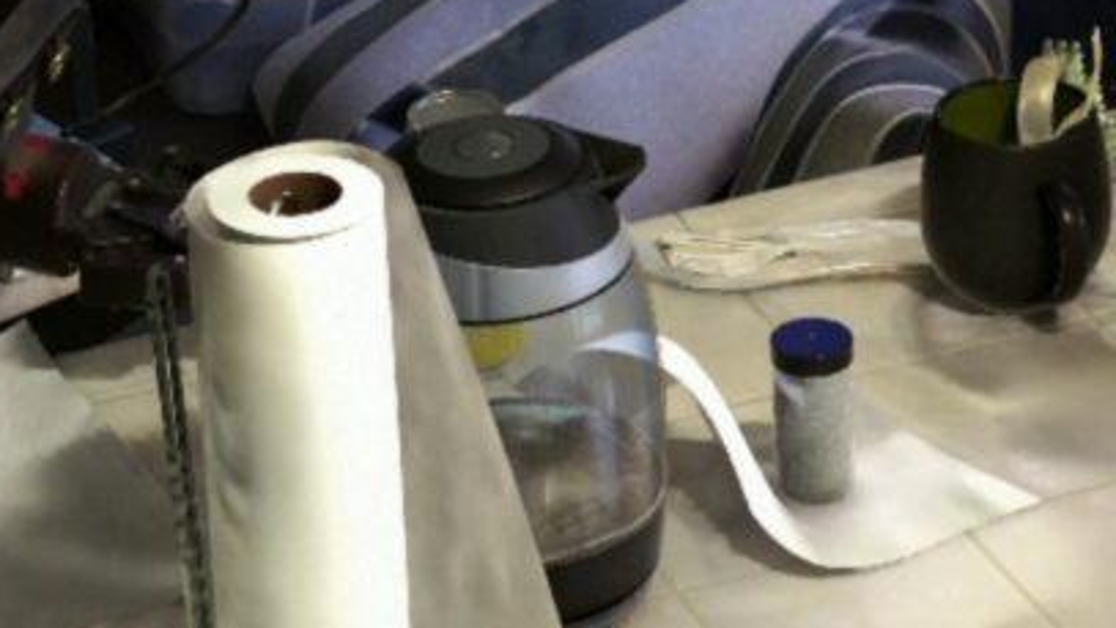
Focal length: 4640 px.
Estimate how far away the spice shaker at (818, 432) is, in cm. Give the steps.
True span ~ 4.0 cm
Edge pixels: (773, 434), (855, 431)
Apparent span = sqrt((855 - 773)**2 + (434 - 431)**2) = 82 px
Distance = focal length * true span / apparent span = 4640 * 4.0 / 82 = 226.3 cm
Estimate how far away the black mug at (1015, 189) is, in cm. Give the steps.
True span ~ 13.0 cm
Edge pixels: (1015, 74), (1015, 311)
Apparent span = 311 - 74 = 237 px
Distance = focal length * true span / apparent span = 4640 * 13.0 / 237 = 254.5 cm
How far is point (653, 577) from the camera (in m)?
2.292
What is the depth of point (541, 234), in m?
2.152
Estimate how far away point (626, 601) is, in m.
2.249
